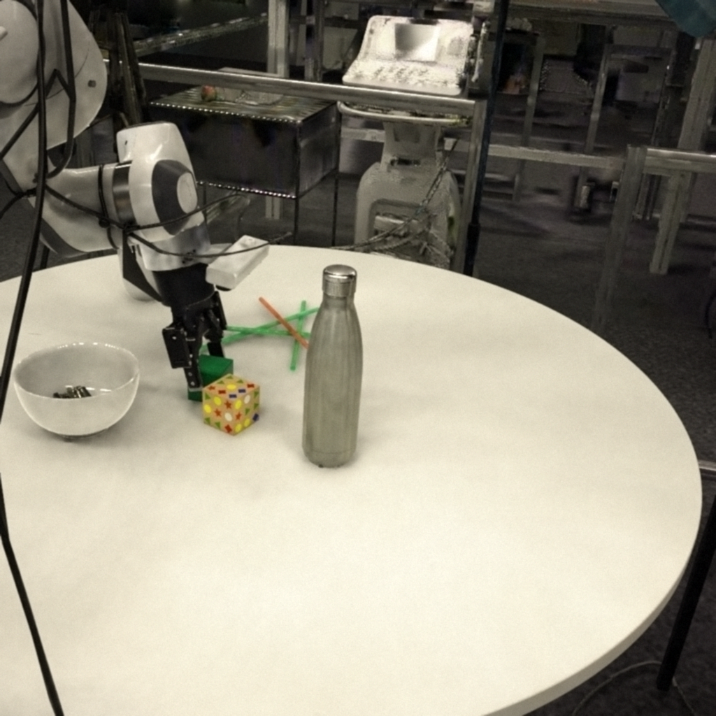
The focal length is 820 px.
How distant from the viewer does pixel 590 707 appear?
5.337 feet

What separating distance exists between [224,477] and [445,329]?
55.2 centimetres

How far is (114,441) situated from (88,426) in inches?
1.89

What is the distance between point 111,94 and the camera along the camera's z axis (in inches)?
85.05

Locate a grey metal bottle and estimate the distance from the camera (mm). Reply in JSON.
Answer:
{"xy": [324, 353], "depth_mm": 950}

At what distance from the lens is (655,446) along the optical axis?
112.2 centimetres

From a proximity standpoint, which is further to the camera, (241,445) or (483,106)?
(483,106)

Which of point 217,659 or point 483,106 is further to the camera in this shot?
point 483,106

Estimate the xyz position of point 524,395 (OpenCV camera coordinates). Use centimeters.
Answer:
(24.8, 5.6, 122.4)

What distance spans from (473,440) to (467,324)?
37.3 centimetres

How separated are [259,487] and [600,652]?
422 mm

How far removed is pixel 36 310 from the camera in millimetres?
1371

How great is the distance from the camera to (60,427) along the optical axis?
100.6 cm

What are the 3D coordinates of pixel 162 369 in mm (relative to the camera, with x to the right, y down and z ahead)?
(-290, 17, 1222)

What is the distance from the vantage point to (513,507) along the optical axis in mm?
981

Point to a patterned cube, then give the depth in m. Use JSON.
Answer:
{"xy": [227, 401], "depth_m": 1.057}

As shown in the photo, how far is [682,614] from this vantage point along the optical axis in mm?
1582

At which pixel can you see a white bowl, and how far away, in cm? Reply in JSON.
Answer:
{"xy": [80, 415], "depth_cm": 99.4}

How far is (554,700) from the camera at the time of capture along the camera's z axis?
163.6cm

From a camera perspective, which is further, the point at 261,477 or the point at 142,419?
the point at 142,419
